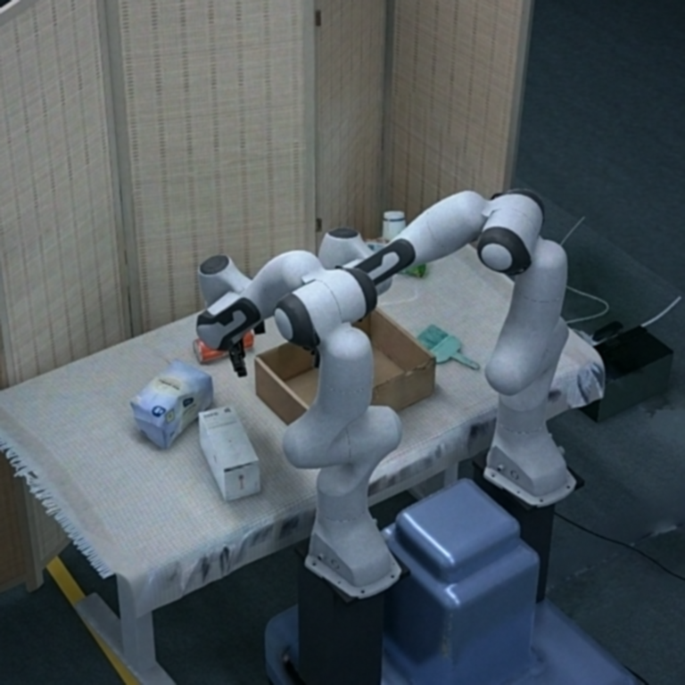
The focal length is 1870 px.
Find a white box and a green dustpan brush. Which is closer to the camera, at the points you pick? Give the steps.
White box: at (240, 478), depth: about 424.9 cm
Green dustpan brush: at (446, 345), depth: about 470.1 cm
Compare the depths: 424.9 < 470.1
Answer: white box
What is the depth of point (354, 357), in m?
3.712
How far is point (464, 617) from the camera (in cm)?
414.2
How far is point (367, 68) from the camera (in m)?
5.040
